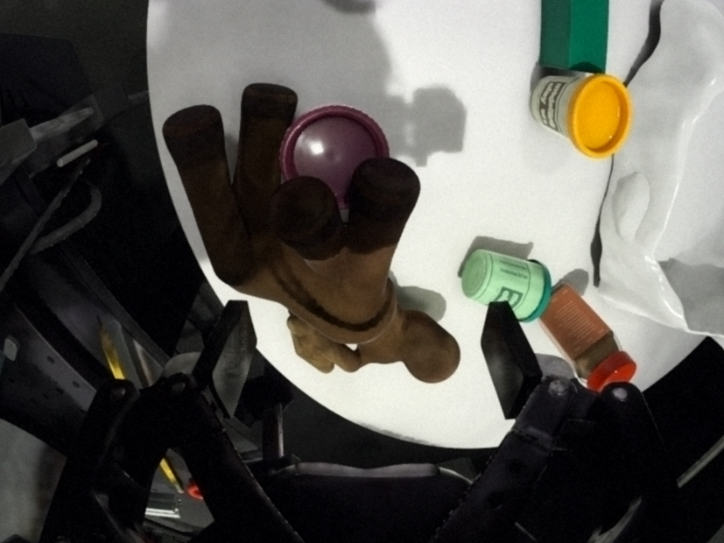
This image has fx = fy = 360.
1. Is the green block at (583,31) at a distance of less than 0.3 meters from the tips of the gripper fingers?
Yep
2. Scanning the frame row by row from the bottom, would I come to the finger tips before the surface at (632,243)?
Yep
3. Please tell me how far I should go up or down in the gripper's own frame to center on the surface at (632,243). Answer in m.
Down: 0.034 meters
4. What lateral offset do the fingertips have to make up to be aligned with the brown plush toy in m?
Left: 0.031 meters
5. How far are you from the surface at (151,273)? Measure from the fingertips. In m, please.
Approximately 0.320 meters
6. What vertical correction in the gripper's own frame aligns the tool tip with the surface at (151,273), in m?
Down: 0.112 meters
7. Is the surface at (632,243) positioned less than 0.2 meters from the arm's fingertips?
Nope
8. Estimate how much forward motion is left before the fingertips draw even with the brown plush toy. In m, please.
Approximately 0.014 meters
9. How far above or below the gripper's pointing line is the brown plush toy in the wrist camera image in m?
Up: 0.026 meters
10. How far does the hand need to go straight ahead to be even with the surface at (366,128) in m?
Approximately 0.057 meters
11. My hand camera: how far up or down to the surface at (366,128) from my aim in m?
Up: 0.055 meters
